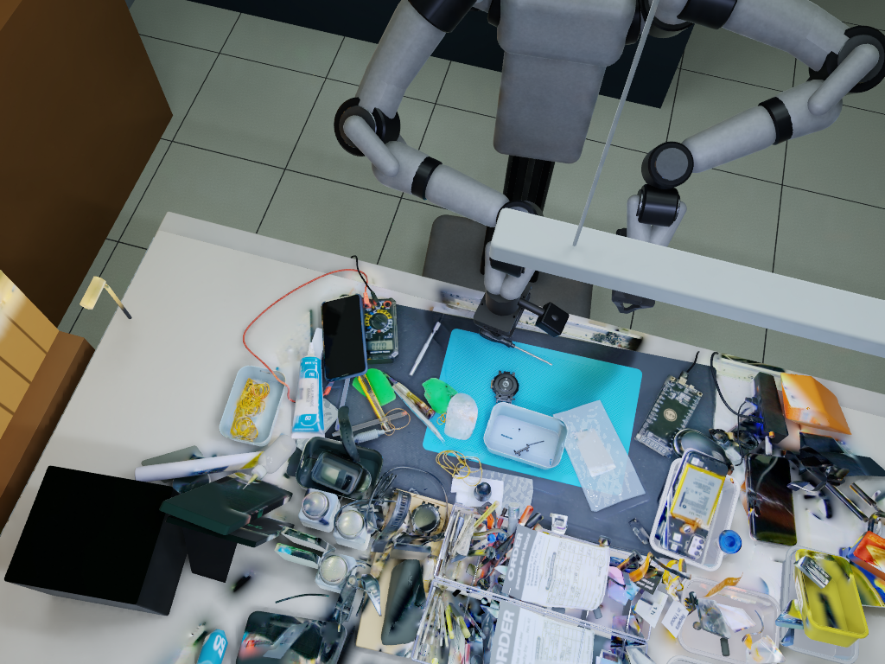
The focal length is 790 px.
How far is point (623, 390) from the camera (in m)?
1.403
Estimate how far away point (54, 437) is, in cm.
134.5
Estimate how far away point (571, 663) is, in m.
1.167
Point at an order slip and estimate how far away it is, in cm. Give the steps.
Location: (554, 577)
Endpoints: (510, 559), (606, 584)
Apparent span = sqrt((606 - 510)^2 + (584 - 559)^2) = 99 px
Real span: about 15.2 cm
Depth = focal length * real span / apparent span = 790 * 15.2 / 99 = 121.3 cm
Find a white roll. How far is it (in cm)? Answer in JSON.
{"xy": [176, 468], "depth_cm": 128.0}
